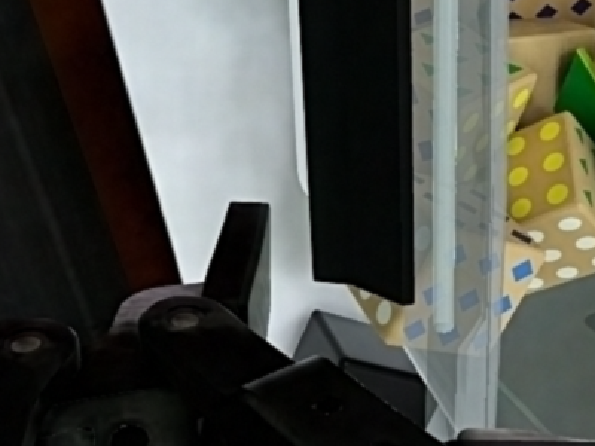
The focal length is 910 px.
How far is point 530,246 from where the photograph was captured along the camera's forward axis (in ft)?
1.189

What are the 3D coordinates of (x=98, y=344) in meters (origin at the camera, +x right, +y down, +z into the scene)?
(-0.026, 0.016, 0.121)

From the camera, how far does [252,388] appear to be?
0.095 m

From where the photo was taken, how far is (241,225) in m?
0.147

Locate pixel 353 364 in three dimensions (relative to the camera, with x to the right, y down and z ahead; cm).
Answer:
(3.2, 8.0, 50.9)

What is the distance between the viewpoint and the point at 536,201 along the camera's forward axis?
0.392 m

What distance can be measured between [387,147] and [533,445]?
0.197 meters

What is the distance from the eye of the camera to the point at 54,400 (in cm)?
10.7

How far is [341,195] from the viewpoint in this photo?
0.306m

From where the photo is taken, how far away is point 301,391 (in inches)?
3.71

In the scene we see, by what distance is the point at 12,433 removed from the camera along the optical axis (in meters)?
0.095

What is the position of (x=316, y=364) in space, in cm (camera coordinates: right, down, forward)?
(0.2, 1.6, 9.9)

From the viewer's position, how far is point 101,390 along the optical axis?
11.2 centimetres
